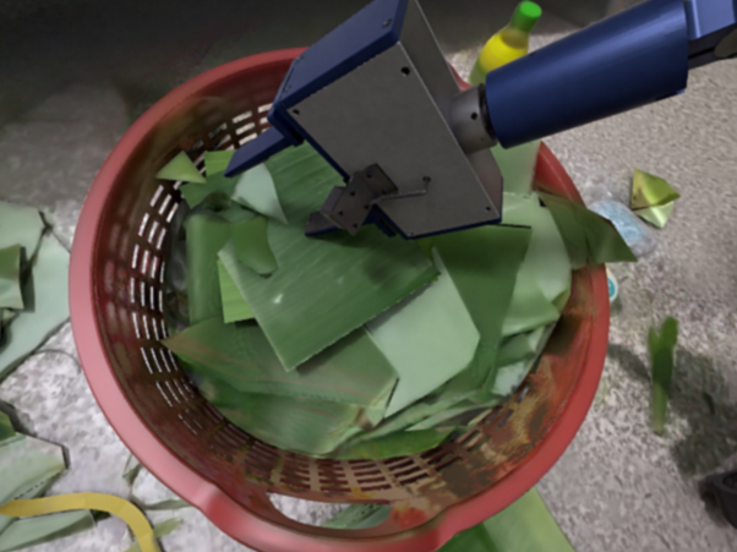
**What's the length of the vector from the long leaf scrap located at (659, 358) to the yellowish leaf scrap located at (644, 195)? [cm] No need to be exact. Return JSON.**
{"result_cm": 31}

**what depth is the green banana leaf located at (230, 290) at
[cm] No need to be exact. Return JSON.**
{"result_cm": 32}

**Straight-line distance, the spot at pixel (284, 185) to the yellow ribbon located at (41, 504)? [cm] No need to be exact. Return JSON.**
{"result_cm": 42}

